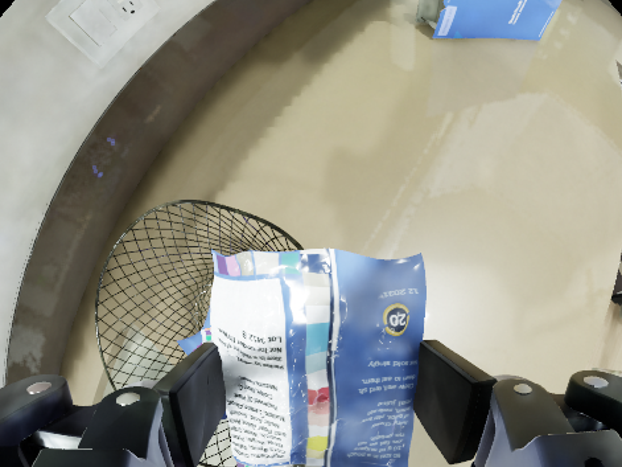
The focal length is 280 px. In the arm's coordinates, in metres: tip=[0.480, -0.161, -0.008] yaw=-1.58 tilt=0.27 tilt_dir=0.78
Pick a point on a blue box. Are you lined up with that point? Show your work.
Blue box: at (447, 1)
Going straight down, the gripper lands at: (336, 353)
Offset right in the image ≈ 0.153 m
Offset up in the image ≈ 0.387 m
Image right, in the arm's axes = (cos(yaw), sin(yaw)) = (cos(-1.58), sin(-1.58)) = (-0.009, -1.000)
Image up, in the arm's axes = (-sin(yaw), cos(yaw)) = (1.000, -0.009)
Move = offset right × image right + offset up × image up = 0.153 × (-0.009, -1.000) + 0.387 × (1.000, -0.009) = (0.386, -0.156) m
New position = tip + move = (0.480, -0.161) + (0.386, -0.156) = (0.866, -0.317) m
Length of the move = √(0.386² + (-0.156)²) = 0.416 m
Lined up (within 0.02 m)? 0.416 ≥ 0.02, so no
